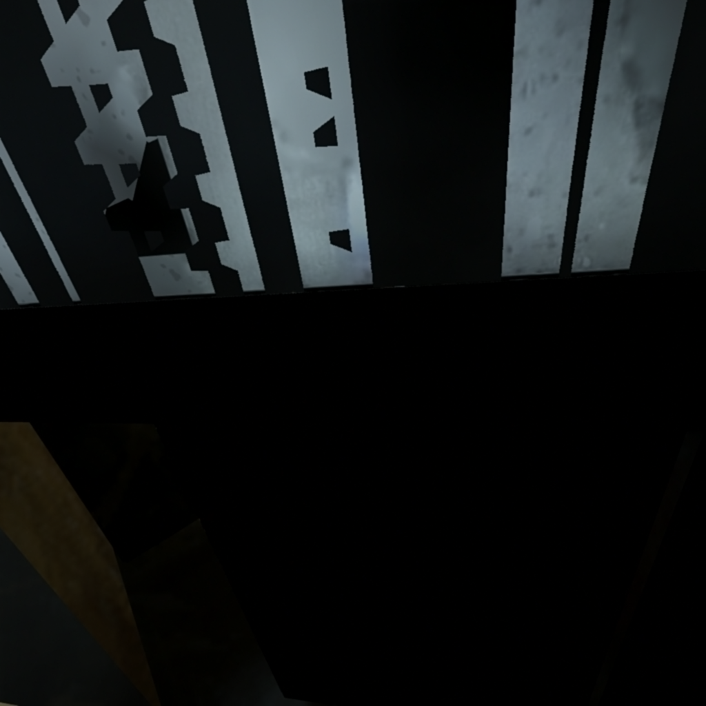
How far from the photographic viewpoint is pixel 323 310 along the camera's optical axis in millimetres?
323

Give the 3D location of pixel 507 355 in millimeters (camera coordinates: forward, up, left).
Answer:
(318, -2, -117)

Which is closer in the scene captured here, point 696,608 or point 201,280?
point 201,280

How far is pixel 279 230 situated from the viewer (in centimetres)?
28.9

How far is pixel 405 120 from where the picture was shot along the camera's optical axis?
9.54 inches

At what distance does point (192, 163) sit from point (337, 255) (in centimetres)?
11.1

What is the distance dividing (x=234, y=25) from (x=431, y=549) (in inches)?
20.43

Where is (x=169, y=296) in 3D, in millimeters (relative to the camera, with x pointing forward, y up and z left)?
(336, 45, 147)

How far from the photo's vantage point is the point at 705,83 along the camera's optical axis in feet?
0.696

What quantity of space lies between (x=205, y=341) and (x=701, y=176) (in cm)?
35.3

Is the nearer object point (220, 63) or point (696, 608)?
point (220, 63)

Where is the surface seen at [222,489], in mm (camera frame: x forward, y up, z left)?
(506, -164, 157)

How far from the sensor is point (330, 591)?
0.587 meters

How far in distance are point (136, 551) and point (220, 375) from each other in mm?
1013

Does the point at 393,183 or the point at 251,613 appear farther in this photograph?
the point at 251,613

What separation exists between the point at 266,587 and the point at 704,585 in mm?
530

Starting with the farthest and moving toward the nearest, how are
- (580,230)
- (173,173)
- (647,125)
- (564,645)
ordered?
(564,645) → (173,173) → (580,230) → (647,125)

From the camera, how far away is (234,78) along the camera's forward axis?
24.5cm

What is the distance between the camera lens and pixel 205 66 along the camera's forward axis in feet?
0.819

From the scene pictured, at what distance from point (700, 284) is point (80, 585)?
101.5 centimetres

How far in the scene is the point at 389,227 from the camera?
0.903ft

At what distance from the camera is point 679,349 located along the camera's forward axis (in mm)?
294

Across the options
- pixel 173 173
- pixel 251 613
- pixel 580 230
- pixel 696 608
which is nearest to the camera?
pixel 580 230
